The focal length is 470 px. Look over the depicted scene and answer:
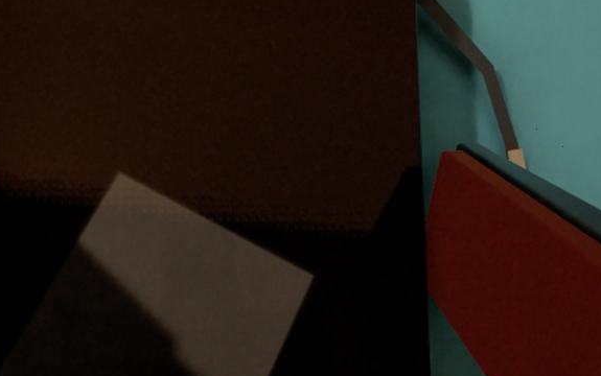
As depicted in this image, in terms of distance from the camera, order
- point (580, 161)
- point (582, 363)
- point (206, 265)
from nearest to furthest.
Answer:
point (582, 363) < point (206, 265) < point (580, 161)

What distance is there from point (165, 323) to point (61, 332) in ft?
0.056

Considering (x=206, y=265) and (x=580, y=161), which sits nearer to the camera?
(x=206, y=265)

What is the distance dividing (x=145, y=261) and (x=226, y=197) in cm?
1.7

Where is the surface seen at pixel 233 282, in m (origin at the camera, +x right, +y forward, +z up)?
(-0.012, 0.077, -0.016)

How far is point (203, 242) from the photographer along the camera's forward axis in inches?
3.02

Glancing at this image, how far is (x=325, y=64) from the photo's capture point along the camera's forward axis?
0.086 metres

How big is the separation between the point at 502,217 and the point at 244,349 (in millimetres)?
43

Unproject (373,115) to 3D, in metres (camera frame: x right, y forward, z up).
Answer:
(0.012, 0.086, 0.012)

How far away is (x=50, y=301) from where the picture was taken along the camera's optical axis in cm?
7.0

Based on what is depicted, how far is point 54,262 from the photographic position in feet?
0.233

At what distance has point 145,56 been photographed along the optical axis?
79mm

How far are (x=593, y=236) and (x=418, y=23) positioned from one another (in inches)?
3.02

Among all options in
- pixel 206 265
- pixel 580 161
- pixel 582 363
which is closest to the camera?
pixel 582 363

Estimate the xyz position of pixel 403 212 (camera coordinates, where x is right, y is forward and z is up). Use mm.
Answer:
(17, 85, -5)

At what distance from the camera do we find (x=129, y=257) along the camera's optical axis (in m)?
0.074

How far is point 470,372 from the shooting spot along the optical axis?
0.107 m

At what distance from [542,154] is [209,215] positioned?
8.1cm

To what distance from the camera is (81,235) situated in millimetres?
73

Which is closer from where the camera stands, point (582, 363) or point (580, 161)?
point (582, 363)

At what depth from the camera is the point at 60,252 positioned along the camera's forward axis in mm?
71
